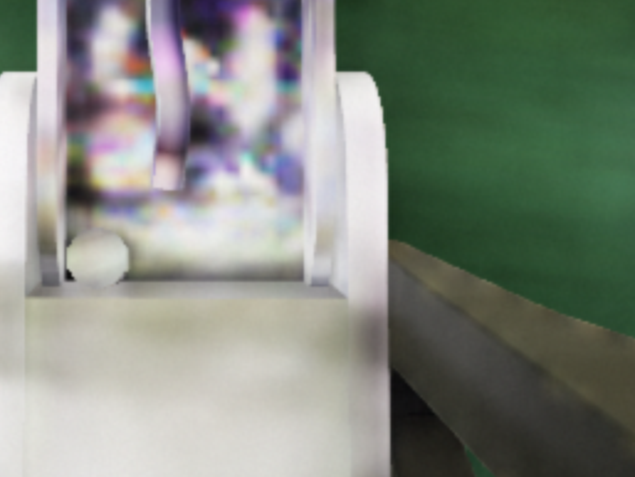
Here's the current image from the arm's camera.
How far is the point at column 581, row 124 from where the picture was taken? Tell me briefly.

About 16.5 centimetres from the camera.

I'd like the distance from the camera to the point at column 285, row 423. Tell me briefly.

Close to 10.9 centimetres.

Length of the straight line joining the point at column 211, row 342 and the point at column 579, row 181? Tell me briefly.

About 7.3 centimetres.

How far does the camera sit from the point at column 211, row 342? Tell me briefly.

Close to 10.8 centimetres.

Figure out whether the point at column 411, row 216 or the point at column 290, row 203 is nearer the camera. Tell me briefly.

The point at column 290, row 203.

